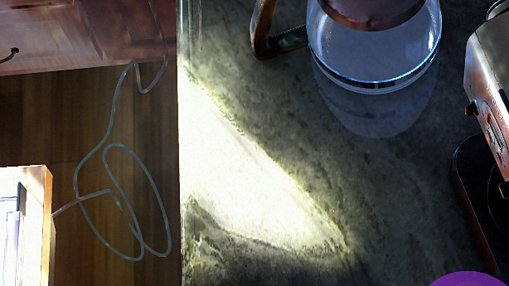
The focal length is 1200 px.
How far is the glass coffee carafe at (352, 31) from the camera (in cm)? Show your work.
Real size ≈ 21.5 cm
Opposite edges: (250, 23), (440, 38)
Size in pixels = sqrt((440 - 250)^2 + (38 - 23)^2) = 191 px
Distance from the camera = focal length * real size / size in pixels = 1200 * 21.5 / 191 = 135.1 cm
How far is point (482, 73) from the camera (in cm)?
105.5
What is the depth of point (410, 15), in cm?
127.3
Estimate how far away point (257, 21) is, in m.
1.338
